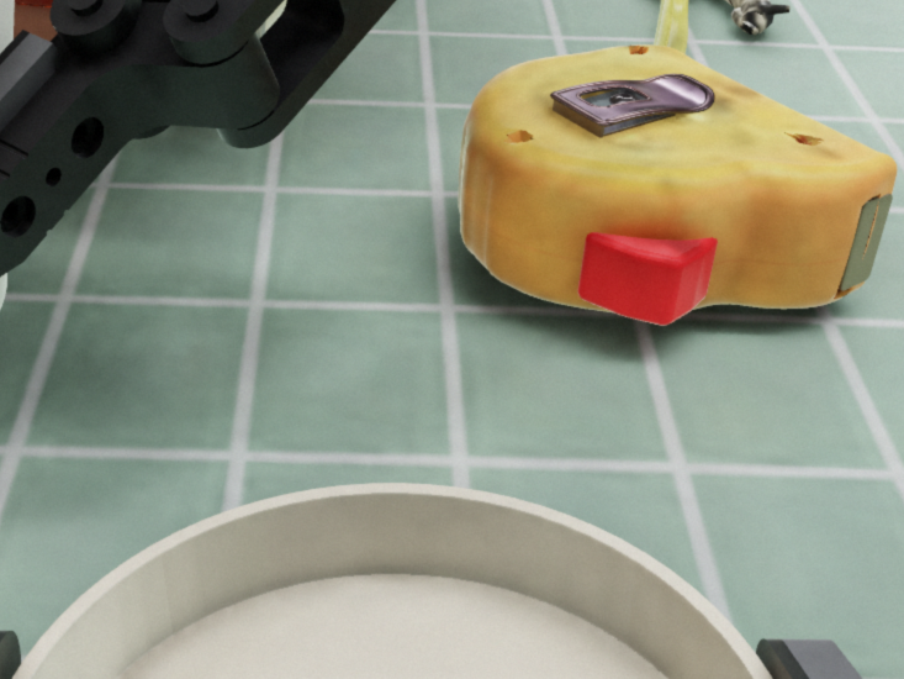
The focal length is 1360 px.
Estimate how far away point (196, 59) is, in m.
0.194
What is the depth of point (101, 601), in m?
0.147
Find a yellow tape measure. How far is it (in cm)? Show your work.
Pixel: (706, 174)
Edges: (516, 289), (785, 106)
Size in pixels = sqrt((785 - 516)**2 + (289 - 106)**2) = 325 px
Real size ~ 6.6 cm
Depth = focal length * real size / size in pixels = 1360 * 6.6 / 325 = 27.6 cm
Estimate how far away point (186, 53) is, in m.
0.194
